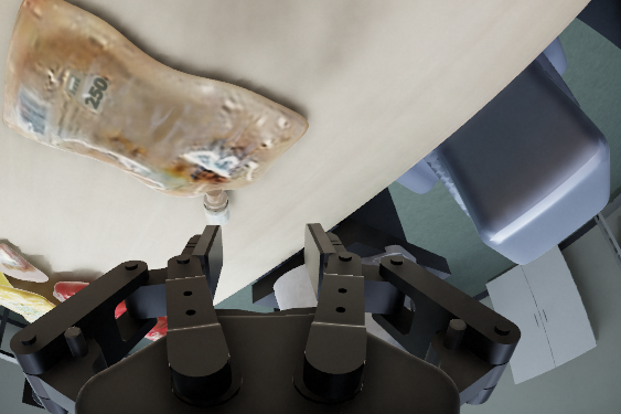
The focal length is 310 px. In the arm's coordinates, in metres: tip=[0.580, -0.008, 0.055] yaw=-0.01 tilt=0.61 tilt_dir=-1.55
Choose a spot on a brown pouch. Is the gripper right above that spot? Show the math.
Brown pouch: pixel (89, 102)
Where the gripper would land: (259, 151)
Gap right in the image ≈ -0.093 m
Gap up in the image ≈ 0.050 m
Image right, in the arm's axes = (cos(yaw), sin(yaw)) = (cos(-0.01), sin(-0.01)) = (1.000, -0.010)
Image up, in the arm's axes = (-sin(yaw), cos(yaw)) = (0.010, 1.000)
Move = gap right × image right + gap up × image up = -0.093 × (1.000, -0.010) + 0.050 × (0.010, 1.000) = (-0.092, 0.051) m
Target = tip + move = (0.580, -0.008) + (-0.092, 0.051) = (0.488, 0.043) m
Length of the move = √((-0.092)² + 0.051²) = 0.105 m
Lined up (within 0.02 m)? 0.105 ≥ 0.02, so no
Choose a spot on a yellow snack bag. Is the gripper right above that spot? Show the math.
Yellow snack bag: pixel (35, 304)
Where the gripper would land: (259, 151)
Gap right in the image ≈ -0.298 m
Gap up in the image ≈ -0.202 m
Image right, in the arm's axes = (cos(yaw), sin(yaw)) = (cos(-0.01), sin(-0.01)) = (1.000, -0.010)
Image up, in the arm's axes = (-sin(yaw), cos(yaw)) = (0.010, 1.000)
Move = gap right × image right + gap up × image up = -0.298 × (1.000, -0.010) + (-0.202) × (0.010, 1.000) = (-0.300, -0.199) m
Target = tip + move = (0.580, -0.008) + (-0.300, -0.199) = (0.280, -0.207) m
Length of the move = √((-0.300)² + (-0.199)²) = 0.360 m
Lined up (within 0.02 m)? 0.360 ≥ 0.02, so no
